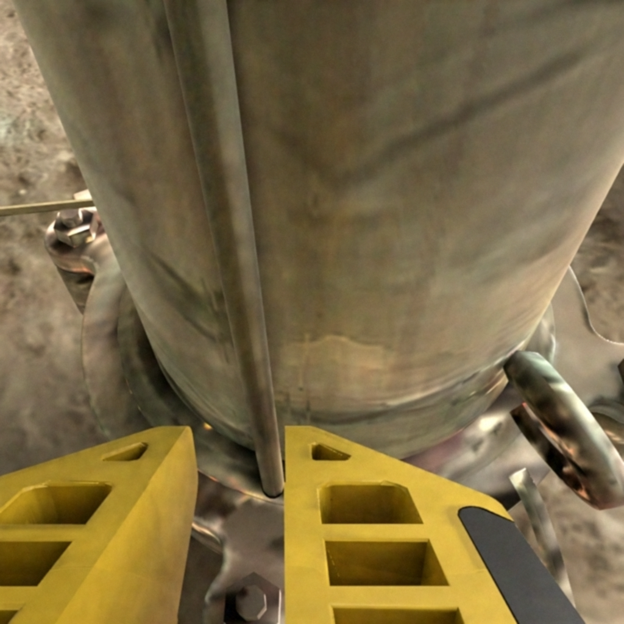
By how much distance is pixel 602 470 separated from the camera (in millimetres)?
115

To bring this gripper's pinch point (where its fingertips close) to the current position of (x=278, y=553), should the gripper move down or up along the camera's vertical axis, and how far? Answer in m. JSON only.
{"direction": "down", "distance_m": 0.032}

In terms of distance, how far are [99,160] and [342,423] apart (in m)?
0.07

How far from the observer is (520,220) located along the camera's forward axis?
0.09 m

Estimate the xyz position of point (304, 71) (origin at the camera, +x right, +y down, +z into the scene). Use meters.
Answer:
(-0.001, -0.024, 0.062)

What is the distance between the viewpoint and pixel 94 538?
6.3cm

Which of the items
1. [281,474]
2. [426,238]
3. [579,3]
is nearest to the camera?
[579,3]

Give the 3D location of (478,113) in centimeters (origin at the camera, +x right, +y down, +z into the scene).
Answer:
(1.8, -2.2, 6.7)

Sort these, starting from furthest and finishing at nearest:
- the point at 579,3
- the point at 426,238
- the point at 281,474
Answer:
the point at 281,474 → the point at 426,238 → the point at 579,3

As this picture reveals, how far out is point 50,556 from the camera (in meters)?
0.07

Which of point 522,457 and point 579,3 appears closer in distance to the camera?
point 579,3

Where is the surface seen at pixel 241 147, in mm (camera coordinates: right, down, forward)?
(-7, -17, 64)

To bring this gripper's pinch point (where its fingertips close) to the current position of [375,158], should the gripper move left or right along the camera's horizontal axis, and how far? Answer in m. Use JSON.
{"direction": "right", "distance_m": 0.019}

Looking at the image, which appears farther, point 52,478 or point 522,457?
point 522,457

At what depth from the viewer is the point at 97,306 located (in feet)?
0.59

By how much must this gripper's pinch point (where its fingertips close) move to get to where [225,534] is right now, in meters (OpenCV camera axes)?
(-0.008, 0.029, 0.041)

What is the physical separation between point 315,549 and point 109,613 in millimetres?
23

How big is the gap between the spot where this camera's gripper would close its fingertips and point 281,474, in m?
0.04

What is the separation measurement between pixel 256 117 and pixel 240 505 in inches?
4.09

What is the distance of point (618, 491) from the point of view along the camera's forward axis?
0.12 metres

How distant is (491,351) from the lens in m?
0.12

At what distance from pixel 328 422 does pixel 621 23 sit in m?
0.09

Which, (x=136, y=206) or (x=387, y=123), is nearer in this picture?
(x=387, y=123)

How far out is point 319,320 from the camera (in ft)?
0.32

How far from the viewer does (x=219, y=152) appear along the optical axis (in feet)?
0.20
